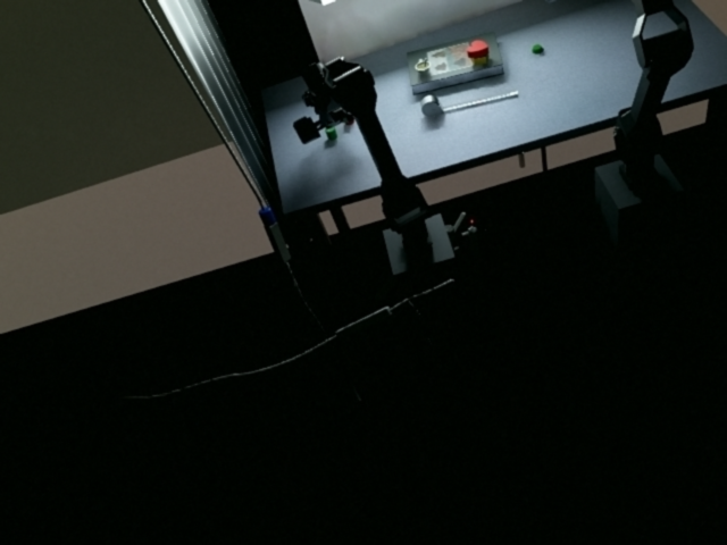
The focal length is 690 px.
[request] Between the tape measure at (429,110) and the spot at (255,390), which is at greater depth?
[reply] The spot at (255,390).
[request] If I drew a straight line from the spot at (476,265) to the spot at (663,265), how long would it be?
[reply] About 2.8 feet.
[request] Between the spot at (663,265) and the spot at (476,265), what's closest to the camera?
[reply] The spot at (663,265).
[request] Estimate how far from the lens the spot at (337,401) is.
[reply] About 7.3 feet.
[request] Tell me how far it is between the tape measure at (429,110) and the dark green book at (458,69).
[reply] About 0.5 feet.
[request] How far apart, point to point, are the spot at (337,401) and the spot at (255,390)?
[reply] About 1.0 feet.
